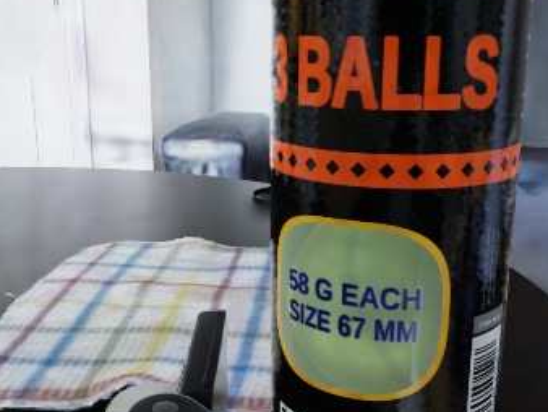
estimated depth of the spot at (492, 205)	19.9 cm
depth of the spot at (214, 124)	205.2 cm
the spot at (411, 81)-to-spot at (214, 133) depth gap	178.7 cm
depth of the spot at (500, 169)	19.8 cm
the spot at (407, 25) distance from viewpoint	18.0 cm
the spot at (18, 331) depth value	45.0 cm
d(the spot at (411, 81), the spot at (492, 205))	4.3 cm
